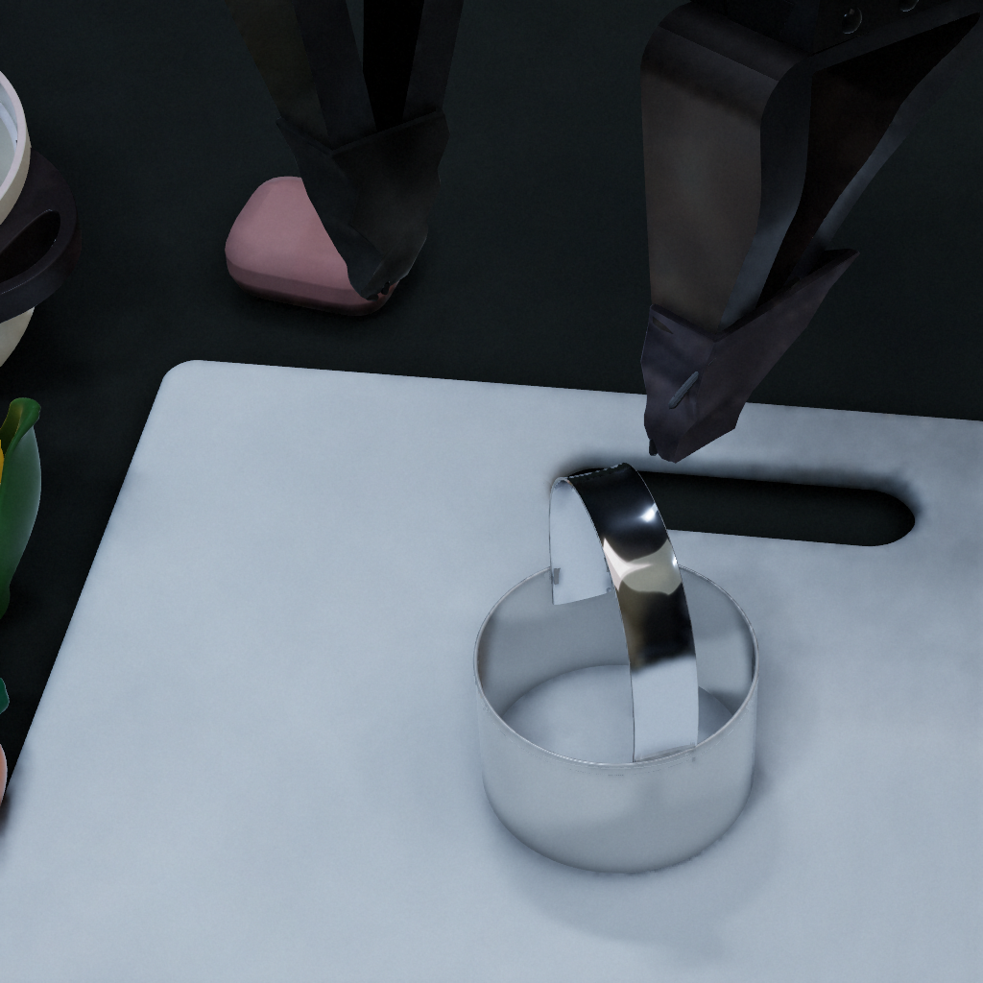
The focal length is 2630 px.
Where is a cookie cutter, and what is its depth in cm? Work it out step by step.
Pixel: (672, 819)
Opposite edges: (616, 464), (616, 873)
Apparent span = 873 − 464 = 409 px
Real span ≈ 8.2 cm
Depth = focal length × real span ÷ apparent span = 2630 × 8.2 ÷ 409 = 52.7 cm
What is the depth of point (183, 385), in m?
0.620
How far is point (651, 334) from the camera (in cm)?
36.6
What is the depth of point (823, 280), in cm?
36.4
